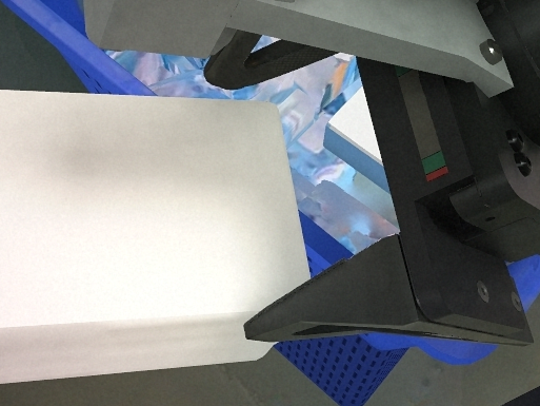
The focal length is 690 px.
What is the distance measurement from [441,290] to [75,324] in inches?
4.52

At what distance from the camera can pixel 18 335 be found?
0.206 metres

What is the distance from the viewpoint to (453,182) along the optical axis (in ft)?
0.477

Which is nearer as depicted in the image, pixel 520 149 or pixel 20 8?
pixel 520 149

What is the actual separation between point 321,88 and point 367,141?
117mm

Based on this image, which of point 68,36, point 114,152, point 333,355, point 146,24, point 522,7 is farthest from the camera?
point 333,355

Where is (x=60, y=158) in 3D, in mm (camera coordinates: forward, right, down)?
(229, -69, -15)

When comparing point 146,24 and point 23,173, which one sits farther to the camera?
point 23,173

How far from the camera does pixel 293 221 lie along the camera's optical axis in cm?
24.3

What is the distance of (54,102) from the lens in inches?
9.35

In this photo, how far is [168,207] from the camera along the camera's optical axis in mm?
232

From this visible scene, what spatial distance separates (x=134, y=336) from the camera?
0.743 feet

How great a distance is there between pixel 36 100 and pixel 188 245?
7.2 centimetres

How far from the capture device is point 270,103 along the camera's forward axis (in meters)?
0.264

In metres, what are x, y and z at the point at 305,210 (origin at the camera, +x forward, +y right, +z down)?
(0.800, 0.042, 0.009)

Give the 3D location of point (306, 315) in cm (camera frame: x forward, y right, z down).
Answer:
(18.1, 1.0, 3.0)

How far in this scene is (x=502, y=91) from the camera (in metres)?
0.153

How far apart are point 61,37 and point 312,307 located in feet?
2.051

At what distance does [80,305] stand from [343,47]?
11.8 centimetres

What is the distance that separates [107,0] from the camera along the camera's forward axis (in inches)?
4.87

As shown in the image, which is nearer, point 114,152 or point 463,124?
point 463,124

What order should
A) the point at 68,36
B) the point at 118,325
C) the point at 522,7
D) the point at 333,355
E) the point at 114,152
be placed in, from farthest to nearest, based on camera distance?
the point at 333,355 > the point at 68,36 > the point at 114,152 > the point at 118,325 > the point at 522,7

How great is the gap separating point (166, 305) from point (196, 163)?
53mm
